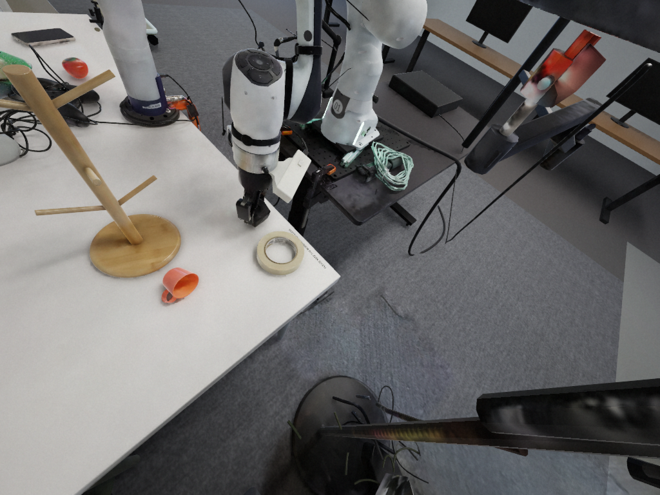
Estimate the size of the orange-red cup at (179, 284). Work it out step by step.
True span ≈ 6.2 cm
Edge pixels: (179, 298), (181, 268)
Span in the image = √((181 - 179)² + (298 - 268)²) = 30 px
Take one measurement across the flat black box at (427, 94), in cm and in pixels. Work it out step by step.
True span ≈ 34.2 cm
Edge pixels: (397, 74), (450, 110)
Span in the image = √((450 - 397)² + (110 - 74)²) = 64 px
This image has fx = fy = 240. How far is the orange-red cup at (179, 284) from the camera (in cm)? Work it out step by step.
Distance from the camera = focal length · true span / span in the image = 240 · 6.2 / 30 = 49.6 cm
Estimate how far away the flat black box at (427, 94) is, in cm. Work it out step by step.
Distance from the camera = focal length · true span / span in the image = 240 · 34.2 / 64 = 128.2 cm
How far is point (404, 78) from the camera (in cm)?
123.9
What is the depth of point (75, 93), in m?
0.307
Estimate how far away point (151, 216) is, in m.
0.575
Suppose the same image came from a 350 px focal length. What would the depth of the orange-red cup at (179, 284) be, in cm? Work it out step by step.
Distance from the camera = focal length · true span / span in the image = 350 · 6.2 / 30 = 72.3 cm
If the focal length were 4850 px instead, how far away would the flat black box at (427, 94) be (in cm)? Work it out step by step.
Distance from the camera = focal length · true span / span in the image = 4850 · 34.2 / 64 = 2591.7 cm
